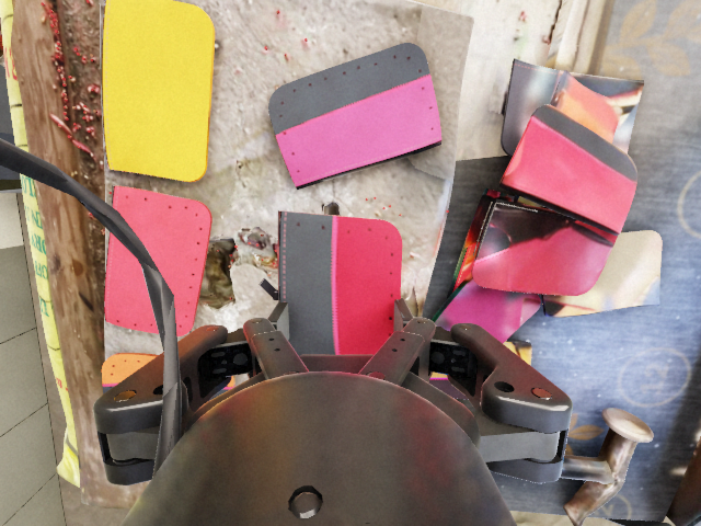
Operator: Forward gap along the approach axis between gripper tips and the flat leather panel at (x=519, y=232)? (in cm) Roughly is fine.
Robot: That'd be 6 centimeters.
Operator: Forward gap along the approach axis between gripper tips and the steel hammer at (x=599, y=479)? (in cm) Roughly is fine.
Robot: That'd be 8 centimeters.
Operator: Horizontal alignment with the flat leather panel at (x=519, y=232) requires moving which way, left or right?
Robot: Right, judging by the image.
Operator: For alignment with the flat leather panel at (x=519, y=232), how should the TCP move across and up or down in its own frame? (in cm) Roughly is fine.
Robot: Move 14 centimeters right and 4 centimeters up.
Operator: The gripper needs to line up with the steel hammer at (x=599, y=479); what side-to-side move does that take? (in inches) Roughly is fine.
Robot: 10 inches right or so.
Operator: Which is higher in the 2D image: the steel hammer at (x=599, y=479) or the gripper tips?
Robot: The gripper tips are higher in the 2D image.
